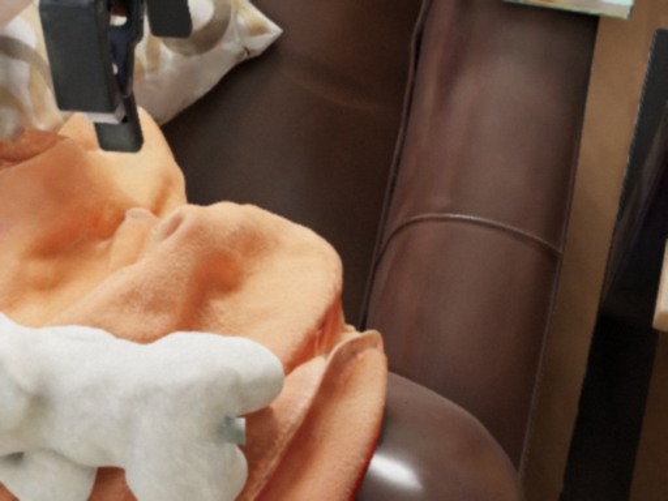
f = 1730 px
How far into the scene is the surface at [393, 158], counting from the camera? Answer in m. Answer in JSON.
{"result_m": 1.51}

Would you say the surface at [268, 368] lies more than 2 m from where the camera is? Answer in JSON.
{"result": false}

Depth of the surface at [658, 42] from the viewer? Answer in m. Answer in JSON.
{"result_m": 1.95}

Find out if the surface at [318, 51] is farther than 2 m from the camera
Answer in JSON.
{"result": false}

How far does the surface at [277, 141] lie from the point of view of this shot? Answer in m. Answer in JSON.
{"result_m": 1.47}

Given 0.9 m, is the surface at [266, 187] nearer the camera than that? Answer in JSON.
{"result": false}

